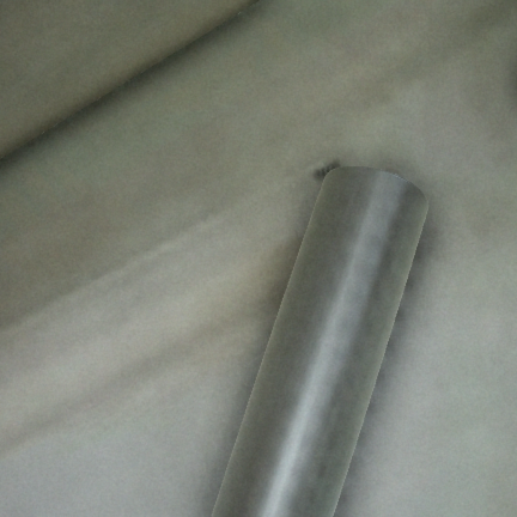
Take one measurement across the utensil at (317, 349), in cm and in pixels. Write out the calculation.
Real span ≈ 2.1 cm
Endpoints: (270, 334), (379, 369)
Apparent span = sqrt((379 - 270)^2 + (369 - 334)^2) = 114 px
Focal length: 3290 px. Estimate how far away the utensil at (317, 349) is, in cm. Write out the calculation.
Distance = focal length * real span / apparent span = 3290 * 2.1 / 114 = 60.6 cm
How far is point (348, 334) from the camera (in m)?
0.61
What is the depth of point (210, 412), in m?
0.63
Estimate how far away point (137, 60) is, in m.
0.65
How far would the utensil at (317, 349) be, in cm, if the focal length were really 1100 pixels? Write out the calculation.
Distance = focal length * real span / apparent span = 1100 * 2.1 / 114 = 20.3 cm
